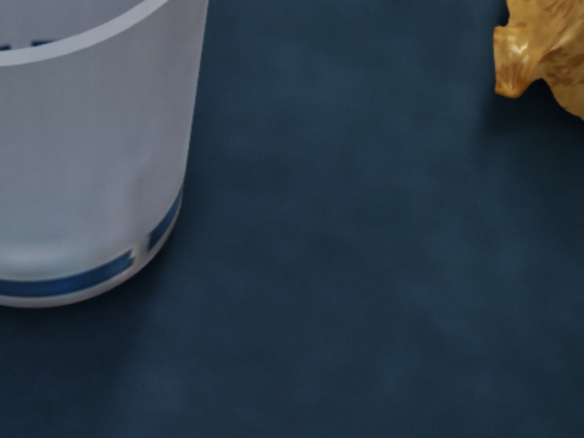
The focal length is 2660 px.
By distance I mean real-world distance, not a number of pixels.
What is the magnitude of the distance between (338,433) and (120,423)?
4.1 cm

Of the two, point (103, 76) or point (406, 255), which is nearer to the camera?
point (103, 76)

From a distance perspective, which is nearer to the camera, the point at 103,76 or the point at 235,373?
the point at 103,76

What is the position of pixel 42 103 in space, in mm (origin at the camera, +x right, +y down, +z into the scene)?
(-42, -19, 444)

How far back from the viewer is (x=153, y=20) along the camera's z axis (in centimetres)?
44.1

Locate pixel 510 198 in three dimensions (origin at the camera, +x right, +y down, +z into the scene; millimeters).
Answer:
(43, -4, 524)

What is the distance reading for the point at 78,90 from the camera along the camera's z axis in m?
0.45

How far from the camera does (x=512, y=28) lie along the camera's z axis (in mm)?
529

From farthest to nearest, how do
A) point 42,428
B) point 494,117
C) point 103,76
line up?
point 494,117 > point 42,428 > point 103,76

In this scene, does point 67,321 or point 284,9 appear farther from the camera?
point 284,9

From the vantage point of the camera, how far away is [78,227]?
48.6 centimetres

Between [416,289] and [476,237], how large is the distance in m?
0.02

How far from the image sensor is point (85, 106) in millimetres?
450

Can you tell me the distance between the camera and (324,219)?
20.56 inches

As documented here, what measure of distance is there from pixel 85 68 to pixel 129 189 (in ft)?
0.16

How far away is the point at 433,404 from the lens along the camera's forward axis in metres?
0.50

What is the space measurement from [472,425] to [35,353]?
0.08m

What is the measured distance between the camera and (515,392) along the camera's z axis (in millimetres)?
499

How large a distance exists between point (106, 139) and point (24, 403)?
6.3 centimetres

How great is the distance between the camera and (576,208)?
0.52 metres

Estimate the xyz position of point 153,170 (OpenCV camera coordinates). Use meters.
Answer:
(-0.025, -0.009, 0.486)

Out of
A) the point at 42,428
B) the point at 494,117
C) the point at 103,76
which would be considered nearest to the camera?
the point at 103,76
